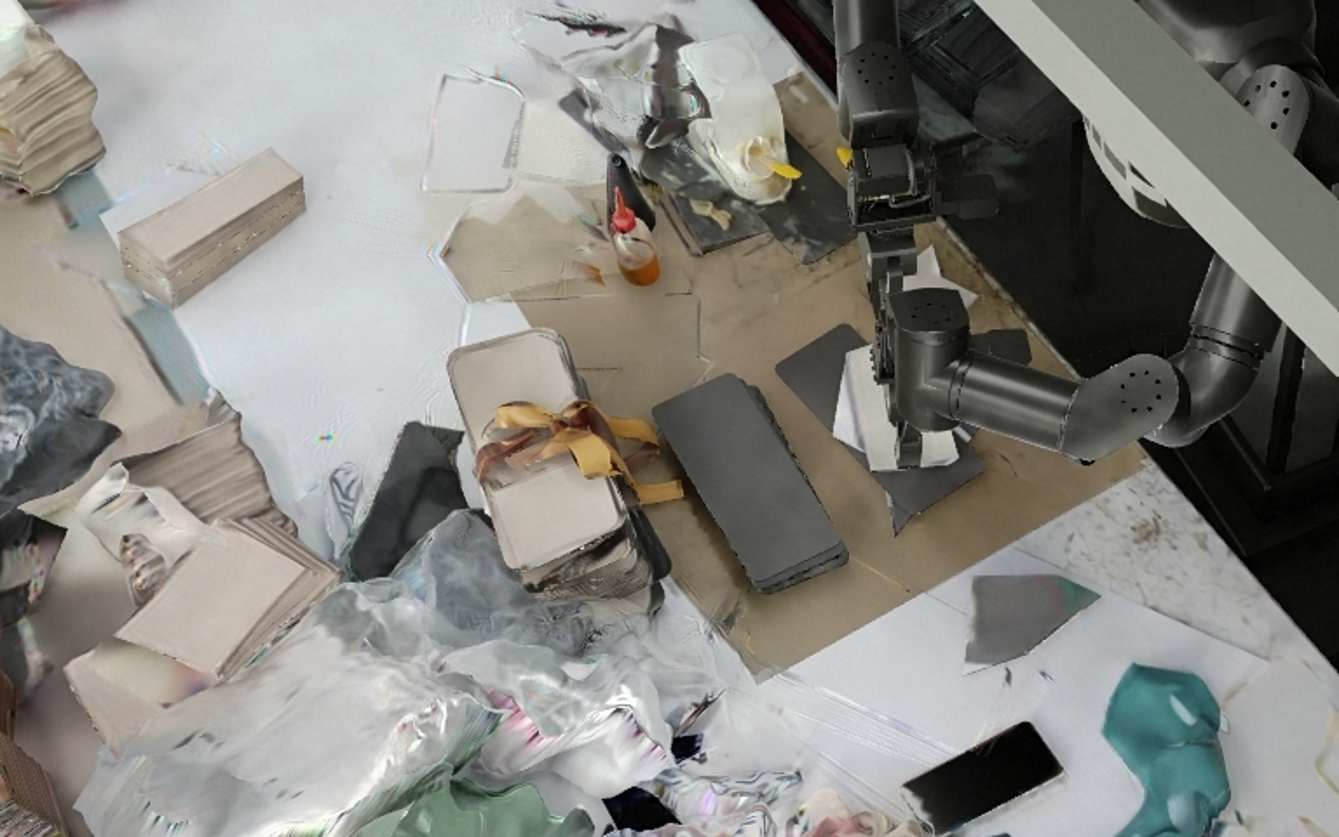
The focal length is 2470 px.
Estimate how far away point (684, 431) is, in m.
2.937
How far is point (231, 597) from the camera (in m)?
2.812
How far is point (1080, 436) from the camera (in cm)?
243.1
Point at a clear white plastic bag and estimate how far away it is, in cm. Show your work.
Position in the image: (569, 698)
Edge pixels: (484, 774), (577, 596)
Span in the image = √((577 − 484)² + (774 − 596)²) = 201 px
Actual span ≈ 23.0 cm
Distance = focal length × actual span / span in the image = 2470 × 23.0 / 201 = 282.6 cm
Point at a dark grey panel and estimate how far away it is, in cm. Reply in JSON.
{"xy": [825, 358], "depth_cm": 303.7}
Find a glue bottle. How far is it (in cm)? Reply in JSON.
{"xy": [644, 255], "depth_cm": 309.3}
